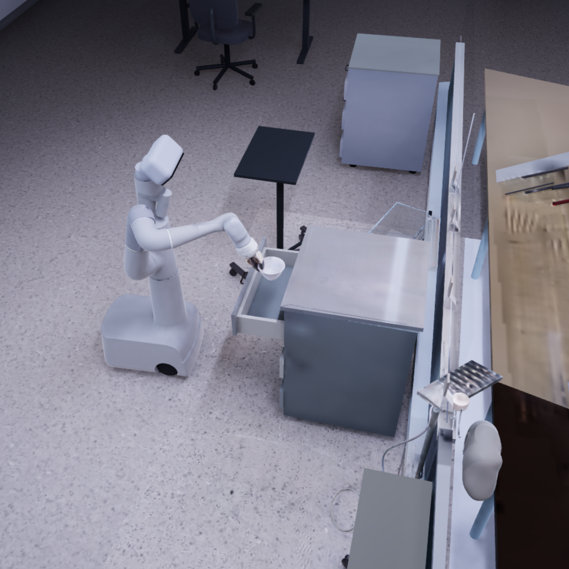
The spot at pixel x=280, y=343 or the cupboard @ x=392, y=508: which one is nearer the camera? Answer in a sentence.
The cupboard @ x=392, y=508 is closer.
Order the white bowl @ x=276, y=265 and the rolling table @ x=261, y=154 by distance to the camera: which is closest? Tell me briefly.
The white bowl, I think.
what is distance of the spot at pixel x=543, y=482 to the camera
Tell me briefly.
Close to 235 cm.
